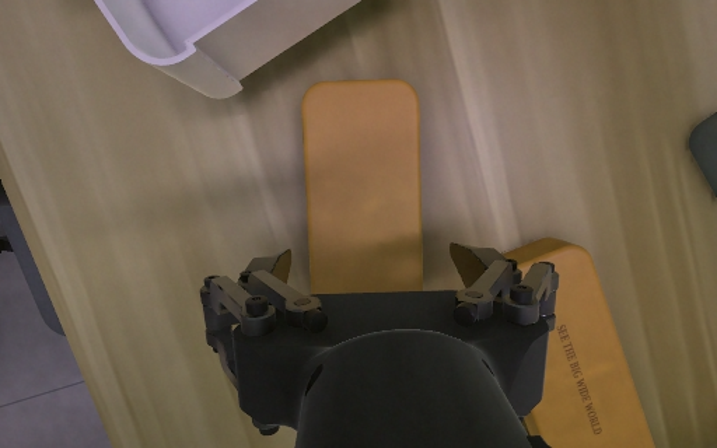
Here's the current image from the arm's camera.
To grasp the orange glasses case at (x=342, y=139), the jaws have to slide left.
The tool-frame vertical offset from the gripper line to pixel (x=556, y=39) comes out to 0.121 m up.
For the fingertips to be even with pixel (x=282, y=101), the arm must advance 0.045 m.
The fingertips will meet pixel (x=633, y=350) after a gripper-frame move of 0.187 m right, 0.085 m down and 0.027 m forward.
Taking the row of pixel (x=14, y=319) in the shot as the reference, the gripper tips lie above it.
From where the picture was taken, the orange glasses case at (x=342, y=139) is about 0.229 m away.
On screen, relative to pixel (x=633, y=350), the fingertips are higher.
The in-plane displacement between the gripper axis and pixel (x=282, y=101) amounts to 0.054 m left and 0.083 m up.
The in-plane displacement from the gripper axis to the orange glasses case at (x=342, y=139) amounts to 0.016 m left and 0.061 m up.
